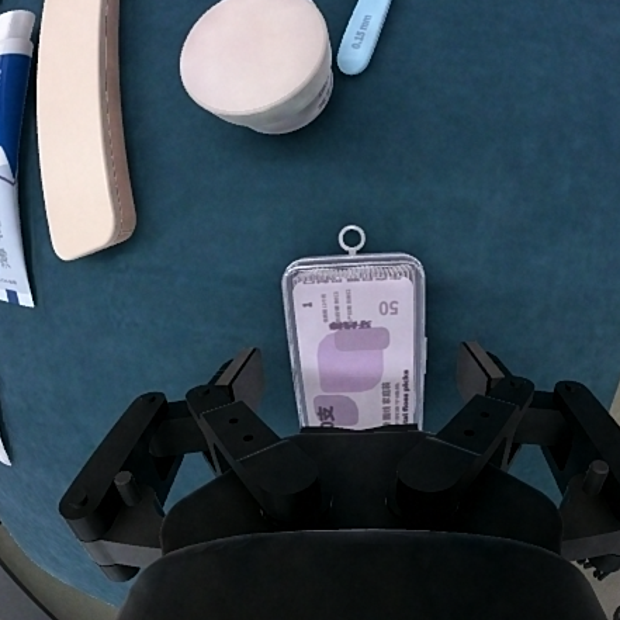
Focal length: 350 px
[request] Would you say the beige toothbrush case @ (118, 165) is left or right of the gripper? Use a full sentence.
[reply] To grasp the beige toothbrush case @ (118, 165), the jaws have to slide left.
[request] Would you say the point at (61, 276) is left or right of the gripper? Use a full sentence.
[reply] To grasp the point at (61, 276), the jaws have to slide left.
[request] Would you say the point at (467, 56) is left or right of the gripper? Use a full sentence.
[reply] To grasp the point at (467, 56), the jaws have to slide right.
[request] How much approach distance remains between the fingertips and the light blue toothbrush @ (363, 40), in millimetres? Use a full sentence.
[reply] Looking down the gripper's axis, the fingertips are behind the light blue toothbrush @ (363, 40) by 12 mm.
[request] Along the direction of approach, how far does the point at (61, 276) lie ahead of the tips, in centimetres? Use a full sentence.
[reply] Measured along the approach axis, the fingertips are short of the point at (61, 276) by 2.1 cm.
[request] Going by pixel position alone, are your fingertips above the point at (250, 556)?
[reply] Yes.
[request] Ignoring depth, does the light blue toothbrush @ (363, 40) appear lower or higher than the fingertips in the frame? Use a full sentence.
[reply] The light blue toothbrush @ (363, 40) is higher in the frame.
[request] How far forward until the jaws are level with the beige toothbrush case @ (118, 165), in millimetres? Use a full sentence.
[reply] Counting only the direction the gripper points, the beige toothbrush case @ (118, 165) is ahead of the jaw tips by 9 mm.
